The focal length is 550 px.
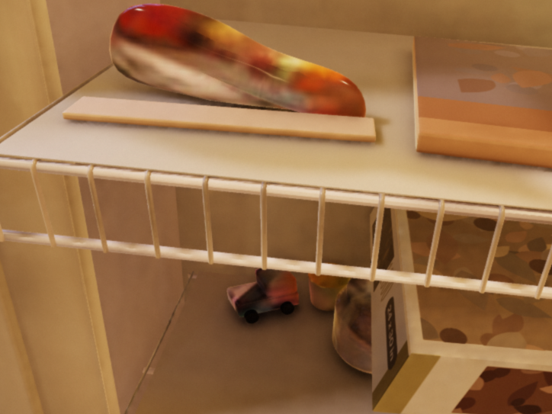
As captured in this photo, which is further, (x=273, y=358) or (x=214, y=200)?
(x=214, y=200)

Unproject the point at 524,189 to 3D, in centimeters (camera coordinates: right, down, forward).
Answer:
(11.1, -0.8, 23.5)

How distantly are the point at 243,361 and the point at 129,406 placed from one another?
0.11m

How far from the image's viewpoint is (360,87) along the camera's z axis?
353 mm

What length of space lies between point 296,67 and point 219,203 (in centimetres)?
33.4

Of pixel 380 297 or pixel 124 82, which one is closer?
pixel 124 82

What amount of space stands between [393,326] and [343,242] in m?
0.24

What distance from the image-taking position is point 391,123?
0.30 m

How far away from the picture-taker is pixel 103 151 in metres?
0.26

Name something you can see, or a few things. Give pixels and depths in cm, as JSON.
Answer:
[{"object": "toy lorry", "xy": [276, 285], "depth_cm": 57.1}, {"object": "wooden ruler", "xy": [367, 132], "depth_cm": 27.3}]

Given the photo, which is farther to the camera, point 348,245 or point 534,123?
point 348,245

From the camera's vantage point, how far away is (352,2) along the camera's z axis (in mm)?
485

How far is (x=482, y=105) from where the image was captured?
0.967 feet

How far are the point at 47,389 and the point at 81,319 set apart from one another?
0.280ft

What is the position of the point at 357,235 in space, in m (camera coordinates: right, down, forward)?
(0.091, 0.031, 0.602)

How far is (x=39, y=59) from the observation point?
314 mm

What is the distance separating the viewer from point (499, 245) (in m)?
0.43

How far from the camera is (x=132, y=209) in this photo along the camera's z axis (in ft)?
1.59
